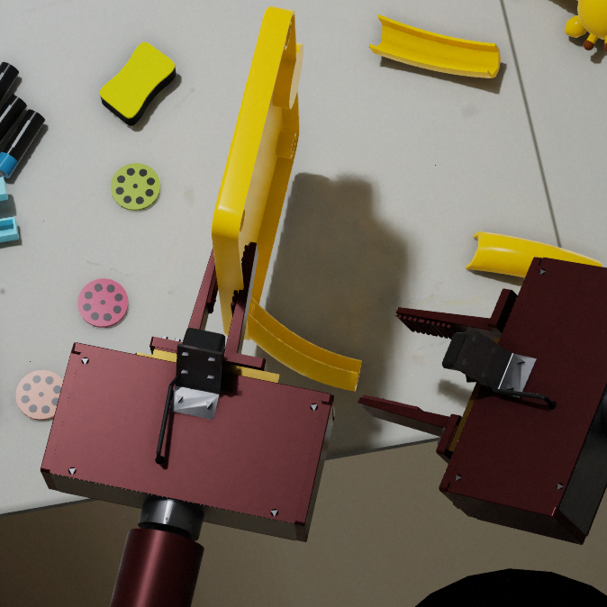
- For this image, determine the depth of the yellow leg at pixel (301, 352).
- 1.65 metres
- For this image, determine the depth of the pink slide disc at pixel (104, 302).
- 1.70 metres
- For this image, determine the depth of the spot at pixel (147, 62).
- 1.75 metres
- For this image, determine the depth of the yellow drawing board at pixel (274, 124).
- 1.64 metres
- For this image, determine the depth of the spot at pixel (298, 492).
- 1.50 metres
- For this image, determine the depth of the spot at pixel (241, 110).
- 1.50 metres
- What's the depth to the spot at pixel (252, 437)?
- 1.51 metres
